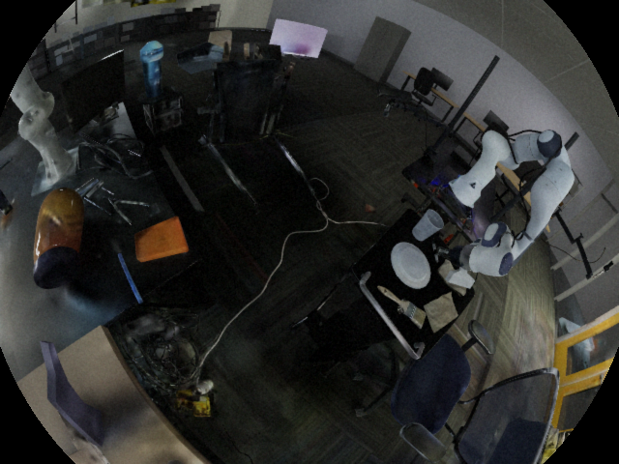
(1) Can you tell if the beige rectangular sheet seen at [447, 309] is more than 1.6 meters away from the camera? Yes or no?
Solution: no
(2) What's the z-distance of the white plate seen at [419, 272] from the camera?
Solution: 0.747 meters
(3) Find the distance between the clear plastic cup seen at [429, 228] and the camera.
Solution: 0.781 meters
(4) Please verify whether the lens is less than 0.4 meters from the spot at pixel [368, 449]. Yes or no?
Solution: no
